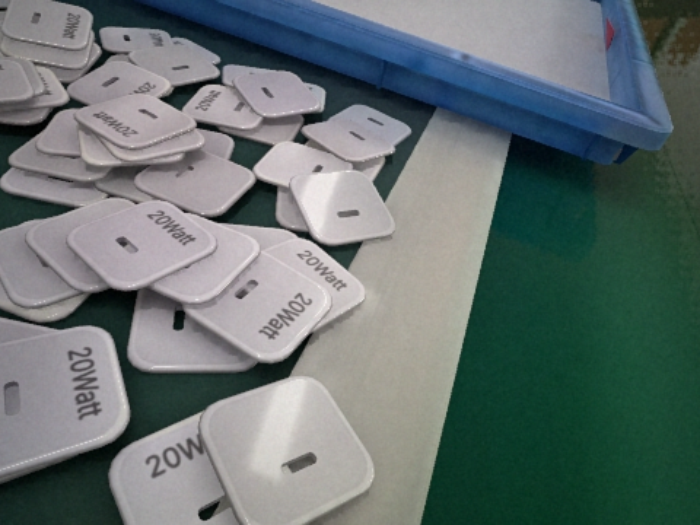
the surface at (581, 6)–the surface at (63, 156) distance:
45.0 centimeters
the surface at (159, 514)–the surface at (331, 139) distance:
14.9 centimeters
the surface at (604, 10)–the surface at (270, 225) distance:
41.3 centimeters
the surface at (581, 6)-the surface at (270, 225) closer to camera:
the surface at (270, 225)
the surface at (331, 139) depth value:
20.8 centimeters
